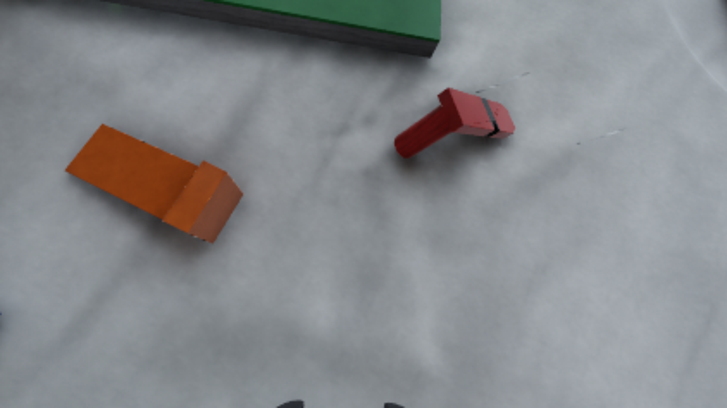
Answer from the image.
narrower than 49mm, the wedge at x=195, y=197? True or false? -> true
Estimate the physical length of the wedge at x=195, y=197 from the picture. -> 73mm
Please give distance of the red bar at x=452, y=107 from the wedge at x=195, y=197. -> 106mm
